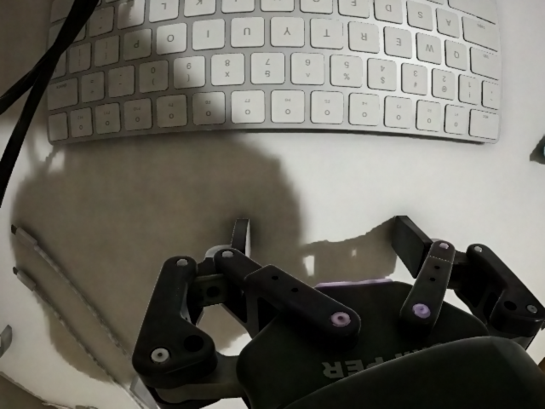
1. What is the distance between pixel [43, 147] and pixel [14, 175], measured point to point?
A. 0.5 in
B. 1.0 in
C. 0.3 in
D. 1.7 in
D
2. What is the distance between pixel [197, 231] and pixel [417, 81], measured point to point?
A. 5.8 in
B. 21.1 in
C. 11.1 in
A
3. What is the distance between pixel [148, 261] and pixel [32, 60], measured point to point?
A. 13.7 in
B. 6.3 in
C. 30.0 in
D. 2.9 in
B
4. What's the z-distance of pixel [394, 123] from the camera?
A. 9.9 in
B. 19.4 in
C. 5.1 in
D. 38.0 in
C
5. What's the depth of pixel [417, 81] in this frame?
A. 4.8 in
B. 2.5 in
A
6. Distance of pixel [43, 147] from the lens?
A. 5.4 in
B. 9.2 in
A
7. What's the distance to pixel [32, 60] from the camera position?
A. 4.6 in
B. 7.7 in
A
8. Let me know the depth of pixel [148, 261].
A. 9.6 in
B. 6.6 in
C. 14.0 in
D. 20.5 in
B
